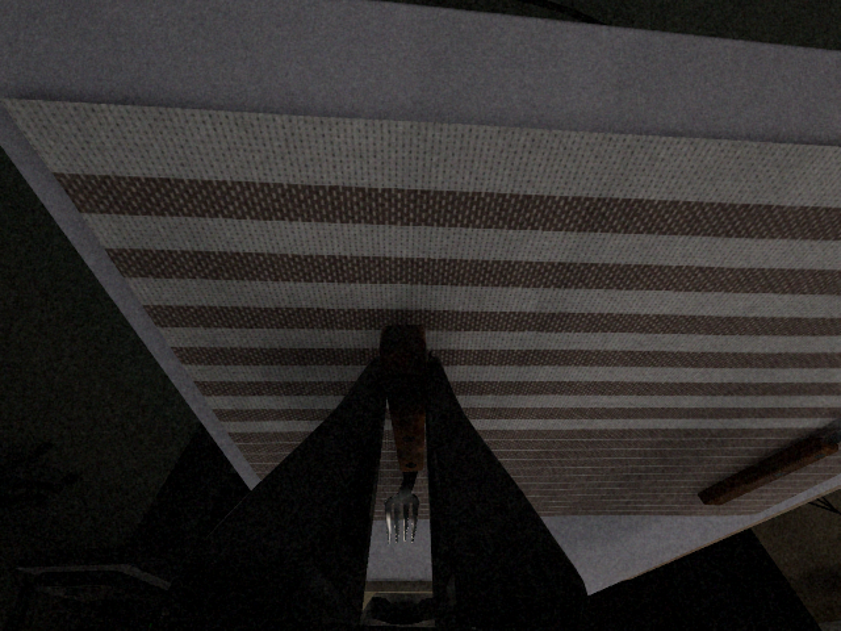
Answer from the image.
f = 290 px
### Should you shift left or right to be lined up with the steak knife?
right

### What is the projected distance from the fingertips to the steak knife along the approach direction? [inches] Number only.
0.7

